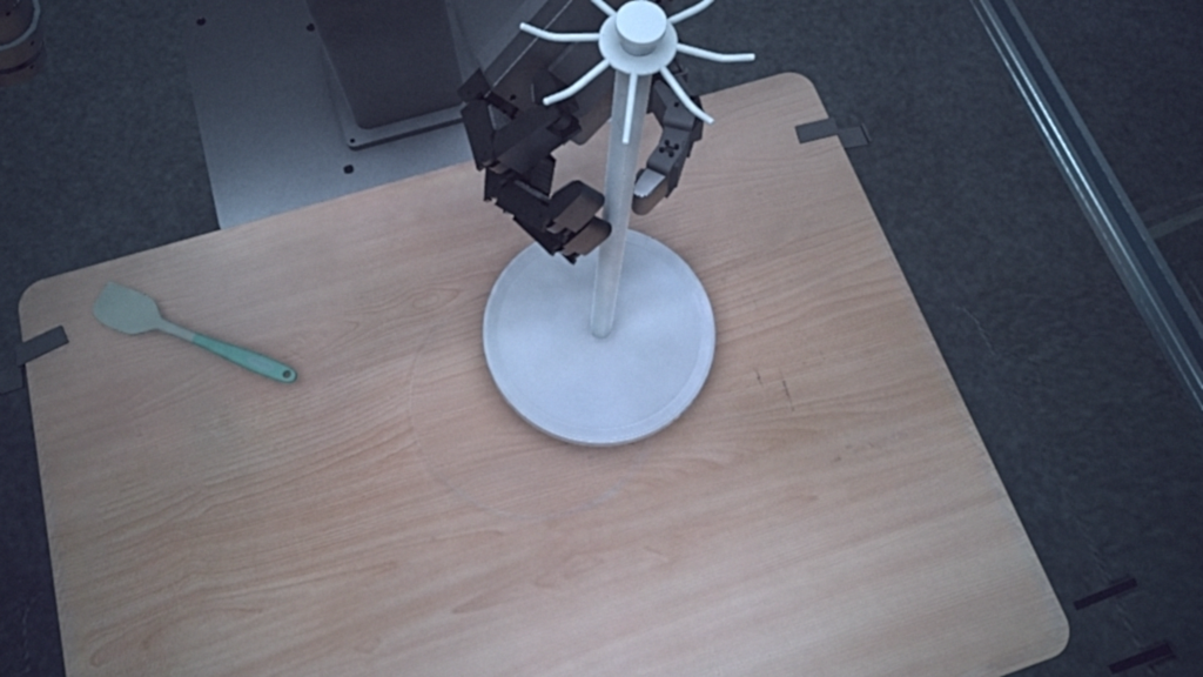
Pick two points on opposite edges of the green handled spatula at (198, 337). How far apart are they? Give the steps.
Physical span ~ 20.6 cm
Edges: (97, 299), (297, 374)
Span in pixels = sqrt((297 - 97)**2 + (374 - 299)**2) = 214 px
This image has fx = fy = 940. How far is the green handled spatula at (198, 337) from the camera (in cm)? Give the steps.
Distance = focal length * physical span / span in pixels = 940 * 20.6 / 214 = 90.5 cm
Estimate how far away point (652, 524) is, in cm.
81.1
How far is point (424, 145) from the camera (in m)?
1.166
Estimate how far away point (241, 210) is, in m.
1.132
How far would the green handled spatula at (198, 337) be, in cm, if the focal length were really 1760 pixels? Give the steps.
Distance = focal length * physical span / span in pixels = 1760 * 20.6 / 214 = 169.4 cm
